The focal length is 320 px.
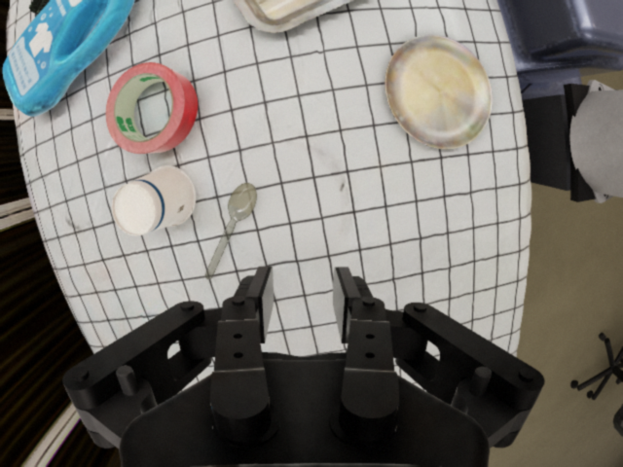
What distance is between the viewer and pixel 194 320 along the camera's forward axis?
0.331ft

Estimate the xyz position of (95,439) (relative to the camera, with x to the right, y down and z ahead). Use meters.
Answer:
(-0.062, 0.059, 0.062)

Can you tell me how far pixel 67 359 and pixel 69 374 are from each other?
2.683 feet

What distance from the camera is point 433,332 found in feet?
0.31

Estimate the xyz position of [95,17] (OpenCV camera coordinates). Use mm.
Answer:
(-266, -266, 260)

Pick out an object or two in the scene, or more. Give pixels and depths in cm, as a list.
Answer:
- white paper cup [155,194]: 27.3 cm
- round metal dish [444,113]: 32.6 cm
- blue pump bottle [64,49]: 25.0 cm
- clear spoon [244,202]: 35.0 cm
- red tape roll [187,102]: 28.9 cm

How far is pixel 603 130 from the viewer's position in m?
0.27

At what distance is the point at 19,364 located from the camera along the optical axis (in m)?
0.42

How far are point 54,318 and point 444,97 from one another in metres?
0.89

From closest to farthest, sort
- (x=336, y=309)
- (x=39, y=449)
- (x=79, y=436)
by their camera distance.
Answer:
1. (x=336, y=309)
2. (x=39, y=449)
3. (x=79, y=436)

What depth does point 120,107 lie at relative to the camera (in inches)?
11.30

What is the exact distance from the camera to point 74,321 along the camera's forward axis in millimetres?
645

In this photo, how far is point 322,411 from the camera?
64 millimetres

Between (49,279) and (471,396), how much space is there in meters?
0.82

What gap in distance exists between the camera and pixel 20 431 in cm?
36.3

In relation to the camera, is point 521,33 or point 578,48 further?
point 521,33

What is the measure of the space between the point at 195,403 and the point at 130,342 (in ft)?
0.11

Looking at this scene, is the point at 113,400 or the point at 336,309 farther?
the point at 336,309
